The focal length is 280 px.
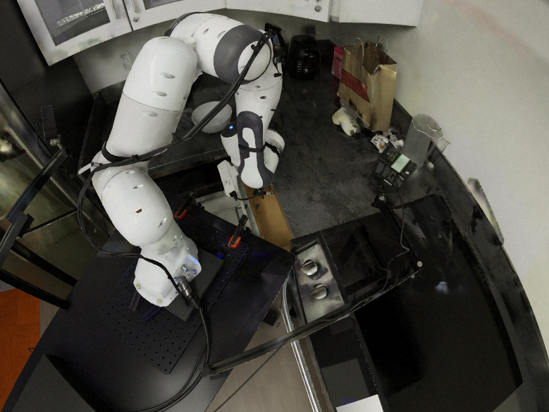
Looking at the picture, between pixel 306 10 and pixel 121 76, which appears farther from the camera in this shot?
pixel 121 76

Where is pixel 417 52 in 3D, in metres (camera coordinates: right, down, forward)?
(0.561, -0.591, 0.864)

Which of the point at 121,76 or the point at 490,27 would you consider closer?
the point at 490,27

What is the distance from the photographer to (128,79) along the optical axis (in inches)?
13.99

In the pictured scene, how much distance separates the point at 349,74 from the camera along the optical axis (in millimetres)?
1012

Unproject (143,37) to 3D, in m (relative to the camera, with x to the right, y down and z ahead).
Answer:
(-0.632, -0.858, 1.100)

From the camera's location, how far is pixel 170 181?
1288 millimetres

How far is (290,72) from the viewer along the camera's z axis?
1334 mm

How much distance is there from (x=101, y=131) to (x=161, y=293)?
37.94 inches

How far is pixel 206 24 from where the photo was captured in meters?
0.373

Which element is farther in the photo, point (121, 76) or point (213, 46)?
point (121, 76)

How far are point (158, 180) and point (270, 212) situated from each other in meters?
0.587

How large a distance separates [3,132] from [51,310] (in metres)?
1.597

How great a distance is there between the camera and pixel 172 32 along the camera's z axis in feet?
1.307

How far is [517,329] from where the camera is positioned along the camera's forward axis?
631 millimetres

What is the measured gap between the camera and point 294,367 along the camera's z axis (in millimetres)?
1359

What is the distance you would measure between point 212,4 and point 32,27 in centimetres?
68.5
